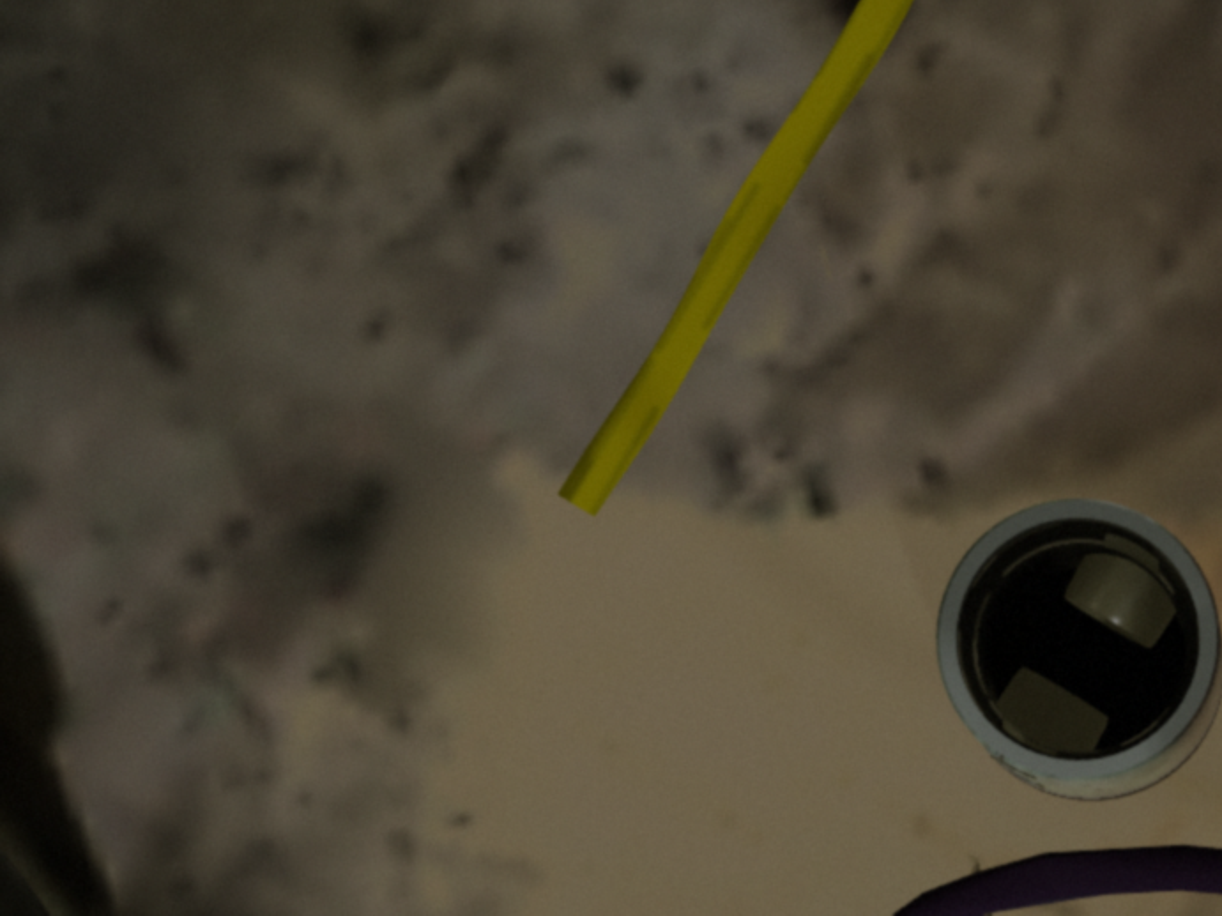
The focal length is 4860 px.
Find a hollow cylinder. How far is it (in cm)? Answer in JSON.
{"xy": [1060, 655], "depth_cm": 109.3}
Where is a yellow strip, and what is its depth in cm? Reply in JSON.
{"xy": [685, 324], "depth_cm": 111.9}
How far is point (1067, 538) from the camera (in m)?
1.047
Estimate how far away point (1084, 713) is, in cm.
106.0
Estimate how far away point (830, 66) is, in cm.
112.3
